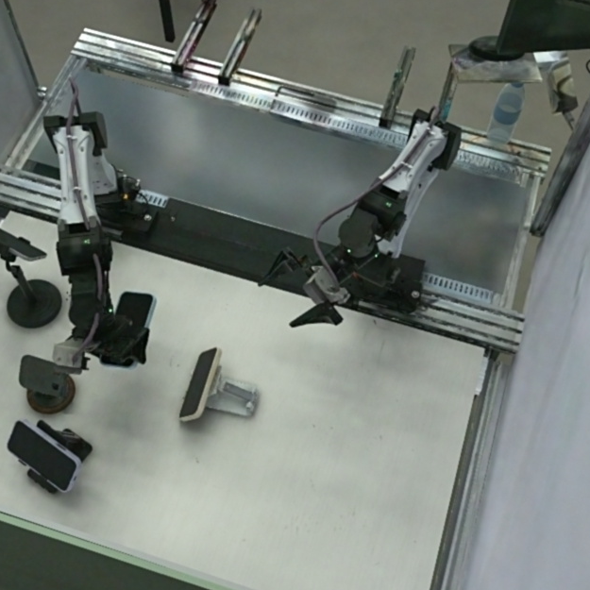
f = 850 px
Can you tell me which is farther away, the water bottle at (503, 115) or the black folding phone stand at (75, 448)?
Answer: The water bottle
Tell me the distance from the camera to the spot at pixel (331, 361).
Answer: About 5.8 feet
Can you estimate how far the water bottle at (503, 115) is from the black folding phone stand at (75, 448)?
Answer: About 3.9 feet
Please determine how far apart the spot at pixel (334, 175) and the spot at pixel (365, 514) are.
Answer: About 2.6 feet
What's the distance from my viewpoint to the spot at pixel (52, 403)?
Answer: About 5.6 feet
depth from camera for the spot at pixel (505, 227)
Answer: About 6.3 feet
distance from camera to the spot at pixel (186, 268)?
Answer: About 6.1 feet
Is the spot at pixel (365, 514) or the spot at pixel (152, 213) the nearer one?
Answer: The spot at pixel (365, 514)
